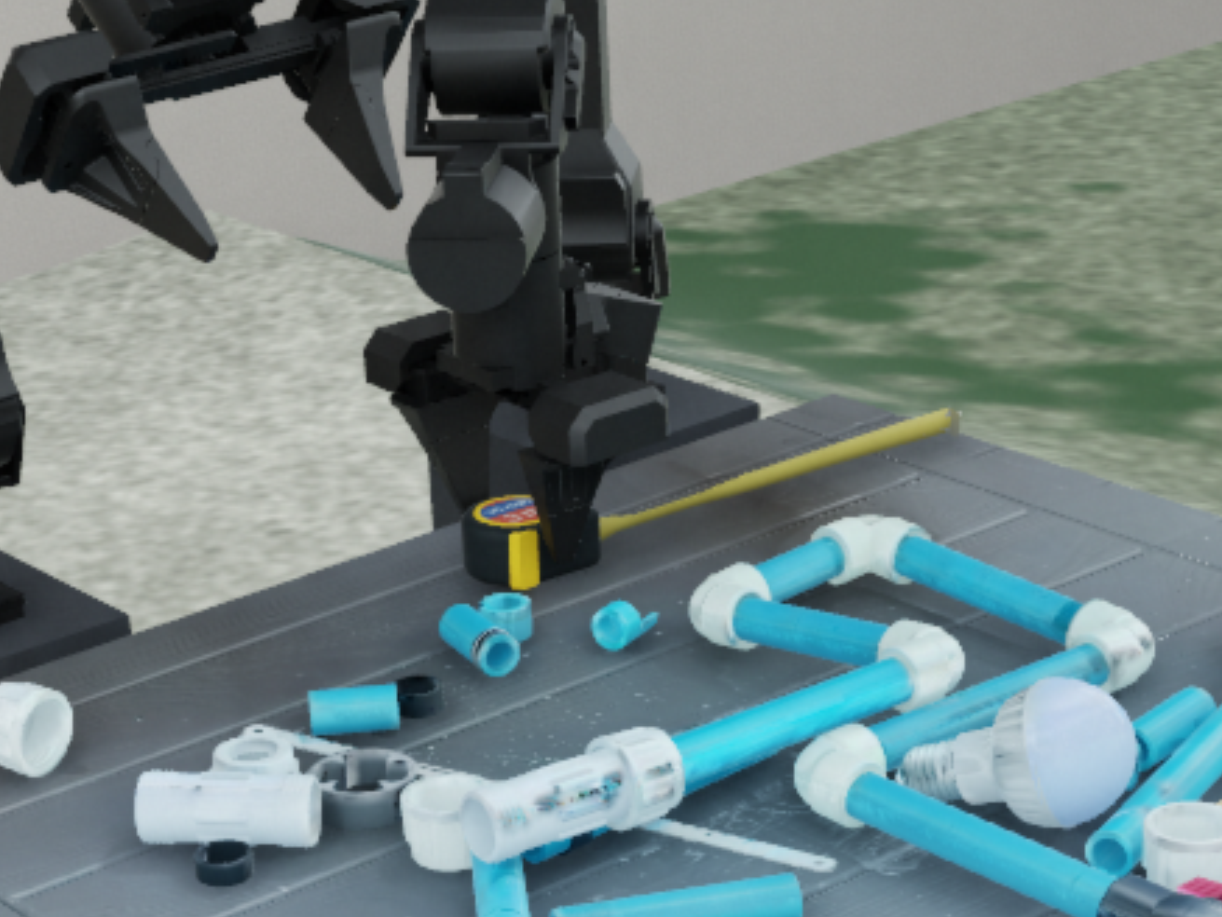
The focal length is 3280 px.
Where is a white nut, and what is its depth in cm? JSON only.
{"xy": [34, 719], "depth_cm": 154.3}
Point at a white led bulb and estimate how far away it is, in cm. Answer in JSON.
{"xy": [1075, 728], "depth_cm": 136.7}
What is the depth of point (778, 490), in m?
1.784
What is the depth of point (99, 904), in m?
1.409
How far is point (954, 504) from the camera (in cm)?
174.7
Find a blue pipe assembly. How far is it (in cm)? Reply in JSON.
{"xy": [1105, 655], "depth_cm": 150.4}
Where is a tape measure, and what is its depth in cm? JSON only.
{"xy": [507, 535], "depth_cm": 167.1}
